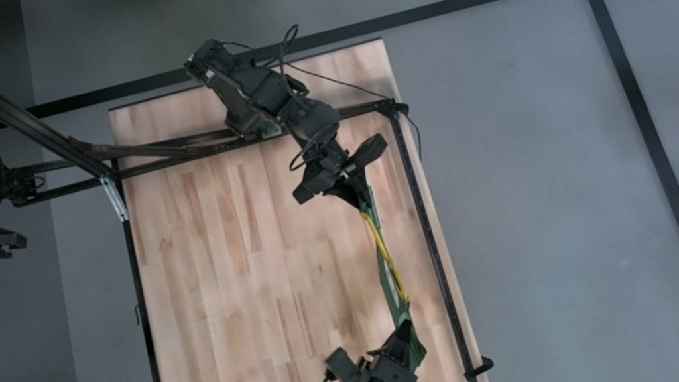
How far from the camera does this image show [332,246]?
1390 mm

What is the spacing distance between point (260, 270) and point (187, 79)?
1323 mm

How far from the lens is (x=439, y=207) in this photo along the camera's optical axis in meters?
2.286

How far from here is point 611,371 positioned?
2140mm

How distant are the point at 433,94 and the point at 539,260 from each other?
825 millimetres

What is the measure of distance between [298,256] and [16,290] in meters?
1.532

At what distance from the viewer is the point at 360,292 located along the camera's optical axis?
1366 millimetres

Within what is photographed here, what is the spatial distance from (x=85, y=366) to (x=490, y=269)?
1680mm

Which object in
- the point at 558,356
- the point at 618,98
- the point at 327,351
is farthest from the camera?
the point at 618,98

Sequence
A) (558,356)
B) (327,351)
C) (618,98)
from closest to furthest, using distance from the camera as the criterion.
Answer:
(327,351), (558,356), (618,98)

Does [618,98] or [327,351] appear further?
[618,98]

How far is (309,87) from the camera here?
58.14 inches

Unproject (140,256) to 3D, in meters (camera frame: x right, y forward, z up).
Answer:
(-0.507, 1.398, -0.167)

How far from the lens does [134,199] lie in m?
1.428

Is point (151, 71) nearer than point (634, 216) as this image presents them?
No

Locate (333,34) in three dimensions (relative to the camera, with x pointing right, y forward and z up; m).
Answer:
(-0.025, 2.432, 0.694)

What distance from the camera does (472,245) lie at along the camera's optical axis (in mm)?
2251

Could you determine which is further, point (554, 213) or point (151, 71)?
point (151, 71)

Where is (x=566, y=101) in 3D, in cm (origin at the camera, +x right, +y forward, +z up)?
(98.0, 236.3, 38.8)

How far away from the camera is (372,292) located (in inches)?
53.74

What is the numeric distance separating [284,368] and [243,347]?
0.369ft

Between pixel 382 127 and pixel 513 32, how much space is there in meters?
1.300

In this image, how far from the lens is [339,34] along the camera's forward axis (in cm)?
243.1
